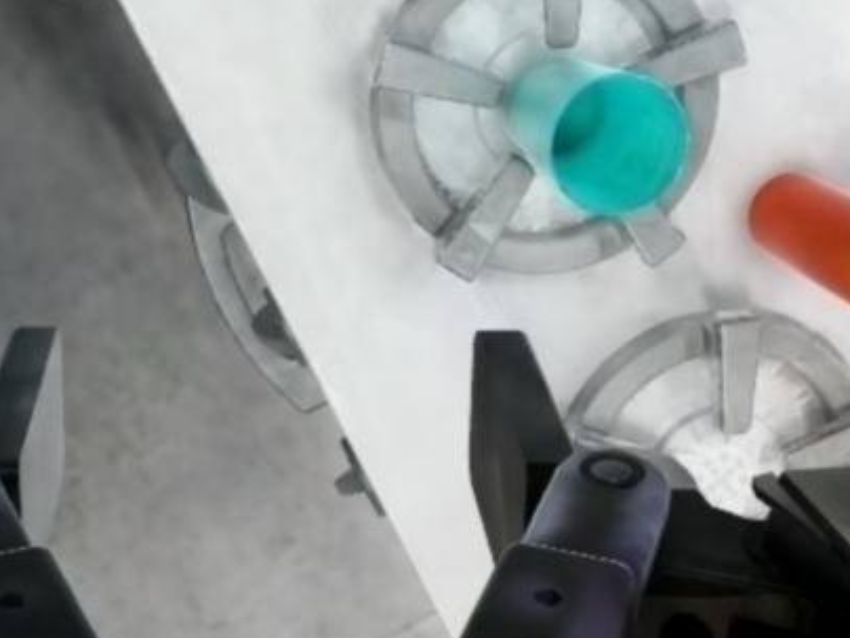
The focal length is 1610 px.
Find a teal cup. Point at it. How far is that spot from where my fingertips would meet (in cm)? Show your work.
Where the fingertips would meet: at (270, 387), depth ≈ 21.6 cm
Teal cup: at (594, 123), depth ≈ 59.7 cm
Ahead = object depth - fingertip depth = 59.7 - 21.6 = 38.1 cm
Right of the fingertips ≈ 12.8 cm
Down from the fingertips ≈ -3.7 cm
Total distance = √(ahead² + right² + down²) = √(38.1² + 12.8² + (-3.7)²) = 40.4 cm
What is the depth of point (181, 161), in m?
0.643
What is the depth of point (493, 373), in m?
0.195
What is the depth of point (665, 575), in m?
0.161
